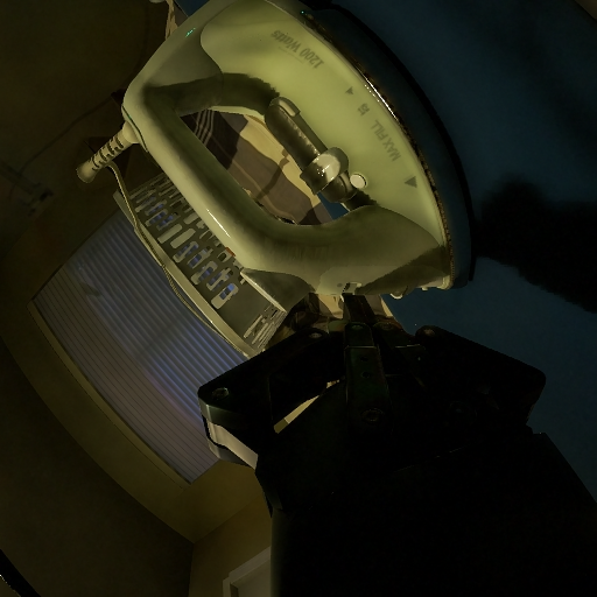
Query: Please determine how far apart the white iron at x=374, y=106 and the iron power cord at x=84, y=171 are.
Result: Taking depth into account, the white iron at x=374, y=106 and the iron power cord at x=84, y=171 are 0.170 m apart.
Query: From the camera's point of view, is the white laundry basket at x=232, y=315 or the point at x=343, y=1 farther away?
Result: As for the point at x=343, y=1 and the white laundry basket at x=232, y=315, the farther away is the white laundry basket at x=232, y=315.
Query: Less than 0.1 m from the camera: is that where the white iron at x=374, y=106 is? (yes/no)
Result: no
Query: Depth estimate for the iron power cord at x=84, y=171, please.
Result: The range from the camera to the iron power cord at x=84, y=171 is 0.145 m.
